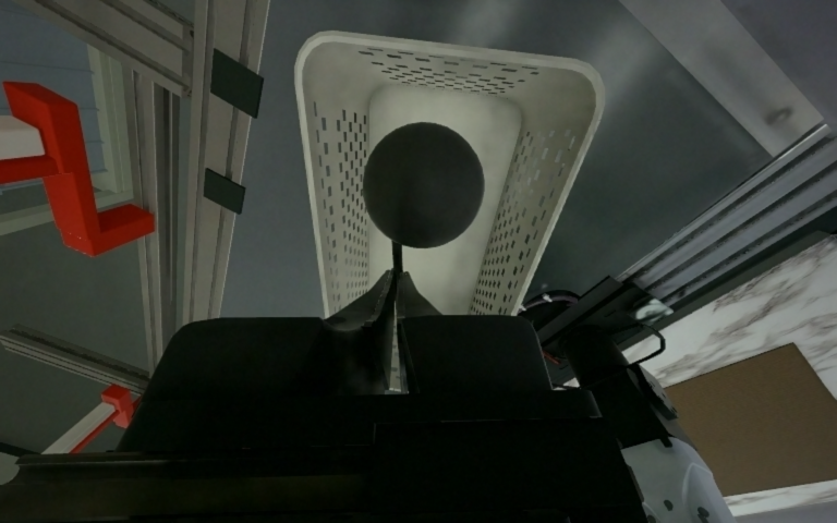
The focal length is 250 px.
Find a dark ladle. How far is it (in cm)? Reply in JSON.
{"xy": [421, 199], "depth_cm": 10.4}
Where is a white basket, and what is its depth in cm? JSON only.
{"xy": [362, 93], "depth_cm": 21.1}
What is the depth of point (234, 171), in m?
0.28
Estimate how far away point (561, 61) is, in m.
0.12
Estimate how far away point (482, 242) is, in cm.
29.5
